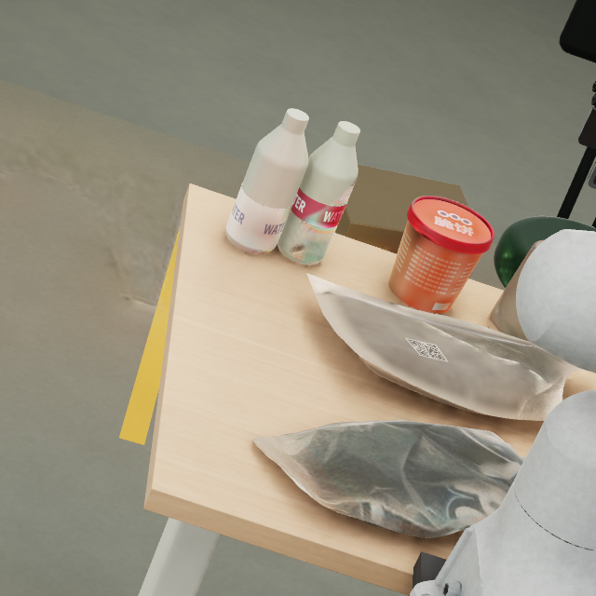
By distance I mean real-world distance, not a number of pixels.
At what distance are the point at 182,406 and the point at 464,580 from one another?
1.139 feet

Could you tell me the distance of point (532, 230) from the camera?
2870 millimetres

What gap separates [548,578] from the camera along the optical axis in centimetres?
152.4

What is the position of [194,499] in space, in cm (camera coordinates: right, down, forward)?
(-9.3, 18.1, 165.7)

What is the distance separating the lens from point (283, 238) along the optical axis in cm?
208.6

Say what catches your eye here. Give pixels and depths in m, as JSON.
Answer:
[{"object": "orange canister", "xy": [416, 264], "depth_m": 2.072}, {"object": "dark grey plastic bag", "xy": [398, 455], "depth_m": 1.760}, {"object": "water bottle", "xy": [266, 191], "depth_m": 2.027}]

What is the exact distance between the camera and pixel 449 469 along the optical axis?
1767mm

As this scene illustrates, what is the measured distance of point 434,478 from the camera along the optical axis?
1749 mm

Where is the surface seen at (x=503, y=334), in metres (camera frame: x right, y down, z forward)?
(0.229, 0.041, 2.063)

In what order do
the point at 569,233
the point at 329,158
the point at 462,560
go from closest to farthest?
the point at 569,233, the point at 462,560, the point at 329,158

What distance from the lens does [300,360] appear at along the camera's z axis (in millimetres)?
1918

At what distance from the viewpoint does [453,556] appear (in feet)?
5.274

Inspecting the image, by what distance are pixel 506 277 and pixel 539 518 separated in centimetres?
130.0

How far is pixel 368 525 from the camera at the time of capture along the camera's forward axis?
1.714 metres

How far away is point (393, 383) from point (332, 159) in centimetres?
26.3

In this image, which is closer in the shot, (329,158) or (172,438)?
(172,438)

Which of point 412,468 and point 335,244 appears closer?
point 412,468

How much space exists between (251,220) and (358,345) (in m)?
0.225
